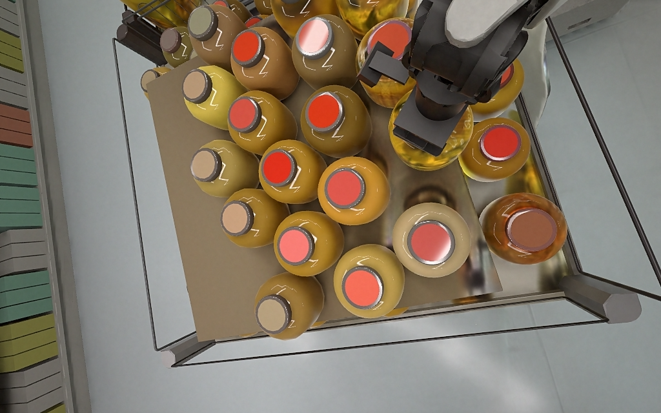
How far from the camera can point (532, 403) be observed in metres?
1.183

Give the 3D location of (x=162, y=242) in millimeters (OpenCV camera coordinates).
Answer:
(-1109, 236, 1847)

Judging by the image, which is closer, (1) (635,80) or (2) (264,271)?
(2) (264,271)

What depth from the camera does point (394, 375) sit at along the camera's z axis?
136.1cm

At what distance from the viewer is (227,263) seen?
0.687m

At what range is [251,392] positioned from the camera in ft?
5.262

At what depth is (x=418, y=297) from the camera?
1.791ft

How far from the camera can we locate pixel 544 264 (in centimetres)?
61.0

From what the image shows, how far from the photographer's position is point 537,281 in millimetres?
613

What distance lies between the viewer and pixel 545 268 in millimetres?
609

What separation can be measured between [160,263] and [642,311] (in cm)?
245.0

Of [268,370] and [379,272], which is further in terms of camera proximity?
[268,370]

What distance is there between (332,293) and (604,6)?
141.3cm

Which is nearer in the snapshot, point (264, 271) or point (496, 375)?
point (264, 271)

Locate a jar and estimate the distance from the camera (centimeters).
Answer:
[317, 233], 49.4 centimeters

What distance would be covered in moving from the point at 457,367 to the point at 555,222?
105.4 cm

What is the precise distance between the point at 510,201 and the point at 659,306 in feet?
3.664

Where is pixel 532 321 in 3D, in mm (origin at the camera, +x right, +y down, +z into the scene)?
(861, 490, 1191)
